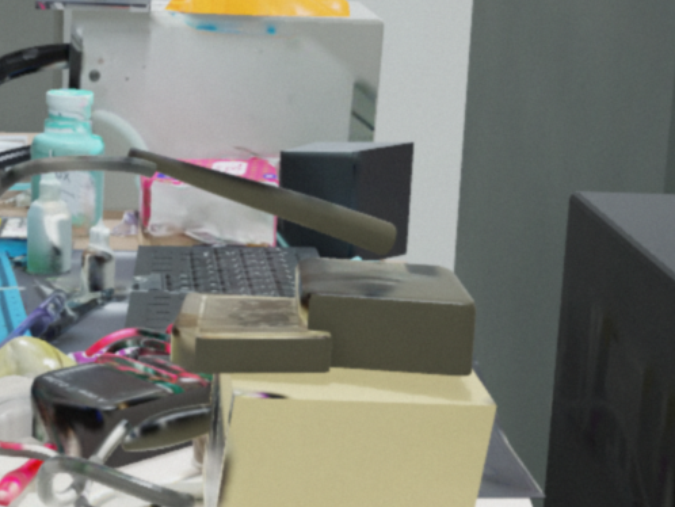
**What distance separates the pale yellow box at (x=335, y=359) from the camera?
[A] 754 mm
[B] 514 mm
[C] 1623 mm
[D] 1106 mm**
A

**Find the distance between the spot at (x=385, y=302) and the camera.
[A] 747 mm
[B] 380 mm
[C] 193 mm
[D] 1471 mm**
A

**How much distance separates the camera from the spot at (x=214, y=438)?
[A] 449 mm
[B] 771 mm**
B

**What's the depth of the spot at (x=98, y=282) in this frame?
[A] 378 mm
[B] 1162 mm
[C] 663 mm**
B

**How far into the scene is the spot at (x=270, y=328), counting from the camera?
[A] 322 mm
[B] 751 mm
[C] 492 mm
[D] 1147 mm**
B

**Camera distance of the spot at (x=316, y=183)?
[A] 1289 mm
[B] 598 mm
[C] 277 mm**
A

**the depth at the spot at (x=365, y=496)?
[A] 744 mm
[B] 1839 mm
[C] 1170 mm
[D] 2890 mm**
A

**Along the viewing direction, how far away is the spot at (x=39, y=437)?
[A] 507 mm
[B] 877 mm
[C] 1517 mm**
B

